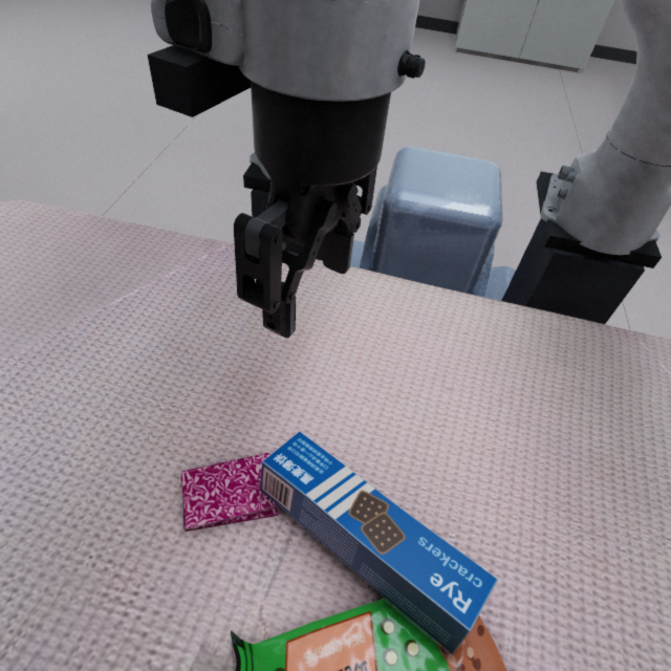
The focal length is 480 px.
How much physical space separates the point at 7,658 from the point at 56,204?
6.258ft

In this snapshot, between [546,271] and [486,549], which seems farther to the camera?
[546,271]

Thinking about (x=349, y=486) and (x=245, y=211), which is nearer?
(x=349, y=486)

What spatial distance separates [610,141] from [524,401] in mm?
408

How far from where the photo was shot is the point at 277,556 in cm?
42.9

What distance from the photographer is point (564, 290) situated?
81.6cm

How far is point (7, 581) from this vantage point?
39.8 cm

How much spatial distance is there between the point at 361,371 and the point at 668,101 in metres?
0.509

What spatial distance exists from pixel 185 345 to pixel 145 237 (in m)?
0.220

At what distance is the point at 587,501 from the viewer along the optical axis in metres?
0.489

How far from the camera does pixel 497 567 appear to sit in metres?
0.439

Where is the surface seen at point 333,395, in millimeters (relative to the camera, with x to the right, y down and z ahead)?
(-2, 68, 548)

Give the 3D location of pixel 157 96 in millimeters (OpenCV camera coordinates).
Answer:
(-96, -129, 262)

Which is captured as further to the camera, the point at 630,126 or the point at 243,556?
the point at 630,126

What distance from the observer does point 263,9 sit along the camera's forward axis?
20.5 cm

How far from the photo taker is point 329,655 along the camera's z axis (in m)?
0.363

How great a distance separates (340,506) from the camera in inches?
15.97
